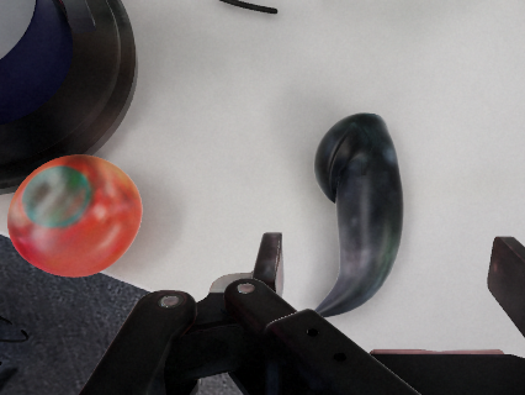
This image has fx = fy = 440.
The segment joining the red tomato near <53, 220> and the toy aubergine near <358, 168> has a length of 15.6 cm.
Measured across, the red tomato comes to 6.0 cm.
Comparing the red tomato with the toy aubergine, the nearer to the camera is the red tomato.
